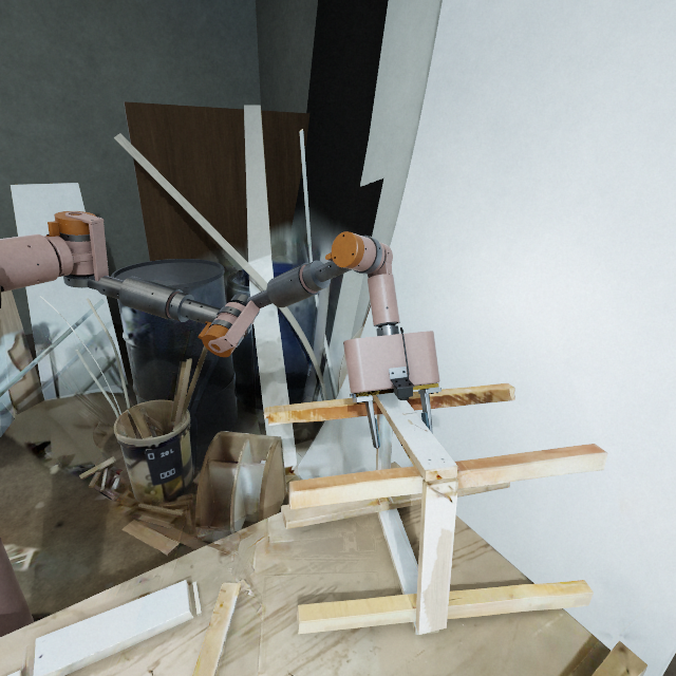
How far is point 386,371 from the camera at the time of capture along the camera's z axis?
26.04 inches

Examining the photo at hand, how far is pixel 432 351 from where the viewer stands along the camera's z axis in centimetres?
67.7

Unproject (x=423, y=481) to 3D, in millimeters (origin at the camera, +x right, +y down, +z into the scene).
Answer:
(113, 191, 572)

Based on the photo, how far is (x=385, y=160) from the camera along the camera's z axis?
208.6 centimetres

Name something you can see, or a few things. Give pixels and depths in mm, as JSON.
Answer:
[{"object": "wooden divided holder", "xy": [237, 481], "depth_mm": 1665}, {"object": "wooden slat", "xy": [227, 605], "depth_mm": 692}]

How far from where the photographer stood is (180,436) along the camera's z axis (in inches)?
70.55

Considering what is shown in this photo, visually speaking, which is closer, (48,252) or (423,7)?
(48,252)

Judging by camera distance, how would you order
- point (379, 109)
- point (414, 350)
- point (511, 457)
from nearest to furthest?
point (511, 457) < point (414, 350) < point (379, 109)

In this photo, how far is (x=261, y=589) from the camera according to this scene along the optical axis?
2.395ft

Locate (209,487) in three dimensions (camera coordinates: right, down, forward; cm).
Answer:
(-51.8, 60.3, 173.3)

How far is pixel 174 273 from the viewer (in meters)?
2.115

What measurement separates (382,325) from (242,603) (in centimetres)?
51.2

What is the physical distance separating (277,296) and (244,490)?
1.193m

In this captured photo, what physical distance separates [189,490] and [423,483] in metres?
1.645

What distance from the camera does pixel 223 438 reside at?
5.994ft

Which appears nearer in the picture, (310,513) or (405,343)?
(405,343)

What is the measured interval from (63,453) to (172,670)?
1.775 meters

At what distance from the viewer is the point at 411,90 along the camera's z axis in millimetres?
1918
